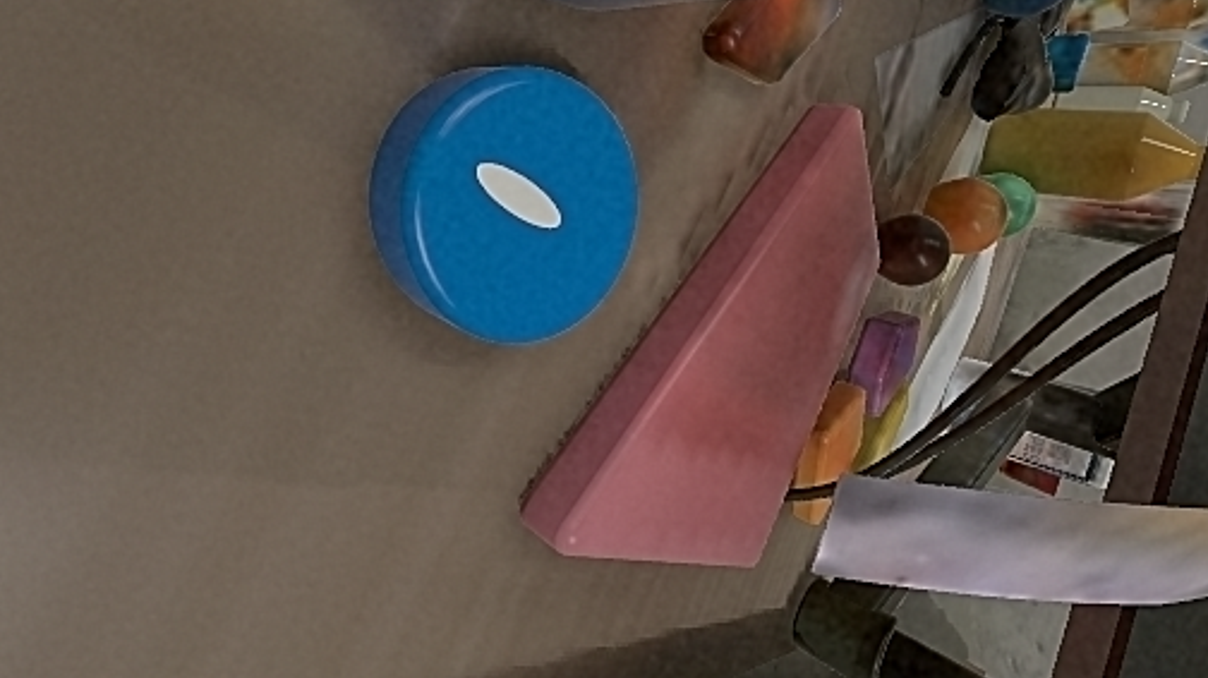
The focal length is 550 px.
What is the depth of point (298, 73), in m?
0.10
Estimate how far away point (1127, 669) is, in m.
0.10
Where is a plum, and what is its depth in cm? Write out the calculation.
Position in the image: (911, 250)
Edge pixels: (914, 213), (914, 287)
Size in the image = 287 − 213 = 74 px
Physical size ≈ 4.5 cm
Distance = focal length × physical size ÷ size in the image = 550 × 4.5 ÷ 74 = 33.4 cm
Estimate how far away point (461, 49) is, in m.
0.12
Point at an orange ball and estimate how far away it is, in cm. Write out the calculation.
Position in the image: (979, 202)
Edge pixels: (946, 182), (992, 244)
Size in the image = √((992 − 946)² + (244 − 182)²) = 77 px
Physical size ≈ 5.6 cm
Distance = focal length × physical size ÷ size in the image = 550 × 5.6 ÷ 77 = 40.0 cm
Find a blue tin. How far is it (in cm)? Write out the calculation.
Position in the image: (511, 226)
Edge pixels: (503, 67), (503, 341)
Size in the image = 341 − 67 = 274 px
Physical size ≈ 5.7 cm
Distance = focal length × physical size ÷ size in the image = 550 × 5.7 ÷ 274 = 11.4 cm
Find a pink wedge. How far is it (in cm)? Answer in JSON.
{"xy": [744, 418], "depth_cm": 21.3}
